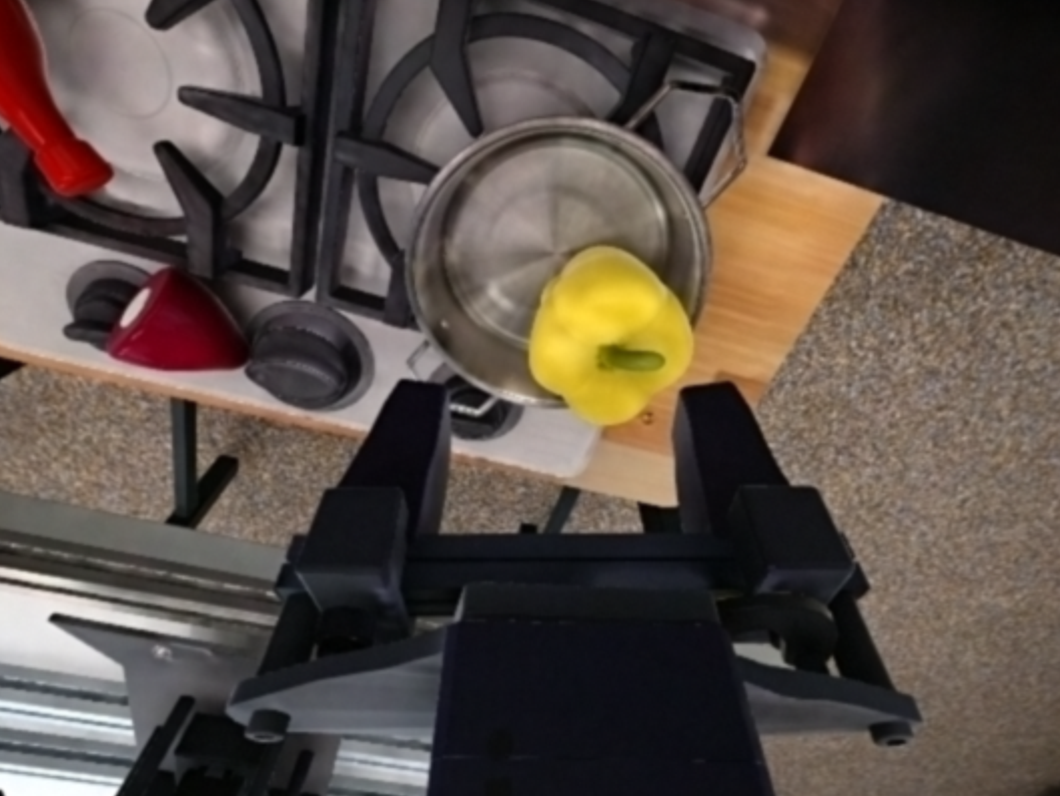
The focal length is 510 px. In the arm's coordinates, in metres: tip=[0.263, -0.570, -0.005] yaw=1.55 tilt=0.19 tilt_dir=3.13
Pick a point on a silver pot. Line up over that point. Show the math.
Silver pot: pixel (499, 197)
Spot straight below the gripper: (558, 354)
Error right in the picture: about -0.020 m
Error up in the picture: about 0.033 m
Picture right, in the arm's axes = (cos(yaw), sin(yaw)) = (cos(1.55), sin(1.55)) = (0.021, 1.000)
Picture up, in the arm's axes = (-sin(yaw), cos(yaw)) = (-1.000, 0.021)
Move = error right * picture right + error up * picture up = -0.020 * (0.021, 1.000) + 0.033 * (-1.000, 0.021) = (-0.033, -0.019) m
New position = tip + move = (0.263, -0.570) + (-0.033, -0.019) = (0.230, -0.589) m
Length of the move = sqrt((-0.033)^2 + (-0.019)^2) = 0.038 m
Already lined up (within 0.02 m)? 0.038 >= 0.02, so no
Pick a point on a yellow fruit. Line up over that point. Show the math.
Yellow fruit: pixel (602, 339)
Spot straight below the gripper: (558, 354)
Error right in the picture: about 0.013 m
Error up in the picture: about 0.002 m
Picture right, in the arm's axes = (cos(yaw), sin(yaw)) = (cos(1.55), sin(1.55)) = (0.021, 1.000)
Picture up, in the arm's axes = (-sin(yaw), cos(yaw)) = (-1.000, 0.021)
Move = error right * picture right + error up * picture up = 0.013 * (0.021, 1.000) + 0.002 * (-1.000, 0.021) = (-0.002, 0.013) m
New position = tip + move = (0.263, -0.570) + (-0.002, 0.013) = (0.261, -0.557) m
Length of the move = sqrt((-0.002)^2 + 0.013^2) = 0.013 m
Already lined up (within 0.02 m)? 0.013 < 0.02, so yes
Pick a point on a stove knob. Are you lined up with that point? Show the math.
Stove knob: pixel (317, 379)
Spot straight below the gripper: (558, 354)
Error right in the picture: about -0.100 m
Error up in the picture: about -0.044 m
Picture right, in the arm's axes = (cos(yaw), sin(yaw)) = (cos(1.55), sin(1.55)) = (0.021, 1.000)
Picture up, in the arm's axes = (-sin(yaw), cos(yaw)) = (-1.000, 0.021)
Move = error right * picture right + error up * picture up = -0.100 * (0.021, 1.000) + (-0.044) * (-1.000, 0.021) = (0.042, -0.101) m
New position = tip + move = (0.263, -0.570) + (0.042, -0.101) = (0.305, -0.671) m
Length of the move = sqrt(0.042^2 + (-0.101)^2) = 0.109 m
Lined up (within 0.02 m)? 0.109 >= 0.02, so no
